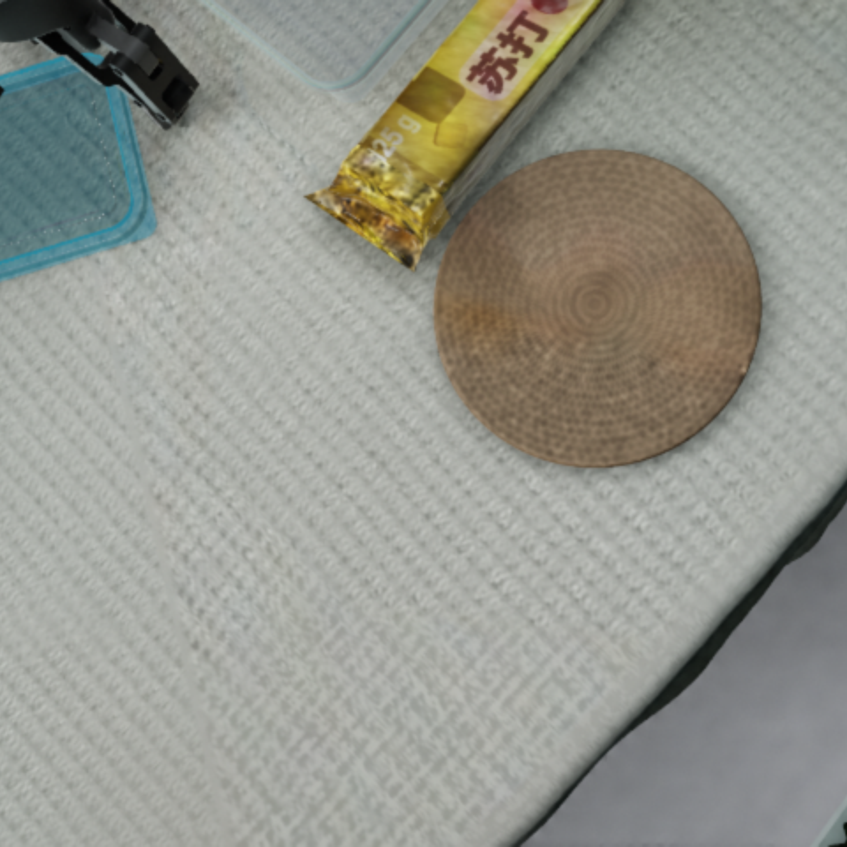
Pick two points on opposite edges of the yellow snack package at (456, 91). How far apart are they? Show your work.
True size ≈ 6.0 cm
Edge pixels: (423, 66), (514, 137)
Size in the image = √((514 − 423)² + (137 − 66)²) = 115 px
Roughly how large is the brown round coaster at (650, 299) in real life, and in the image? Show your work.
True size ≈ 16.4 cm
Edge pixels: (432, 307), (762, 307)
Size in the image = 762 − 432 = 330 px
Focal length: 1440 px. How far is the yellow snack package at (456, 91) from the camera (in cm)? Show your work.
Distance from the camera = focal length × true size / size in the image = 1440 × 6.0 / 115 = 75.1 cm
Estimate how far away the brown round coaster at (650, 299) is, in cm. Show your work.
Distance from the camera = focal length × true size / size in the image = 1440 × 16.4 / 330 = 71.6 cm
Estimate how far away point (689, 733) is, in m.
1.384
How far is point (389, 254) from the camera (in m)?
0.726
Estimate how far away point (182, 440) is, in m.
0.744
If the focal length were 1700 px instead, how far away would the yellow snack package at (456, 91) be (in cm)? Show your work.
Distance from the camera = focal length × true size / size in the image = 1700 × 6.0 / 115 = 88.7 cm
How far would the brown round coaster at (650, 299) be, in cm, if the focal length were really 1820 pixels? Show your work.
Distance from the camera = focal length × true size / size in the image = 1820 × 16.4 / 330 = 90.4 cm
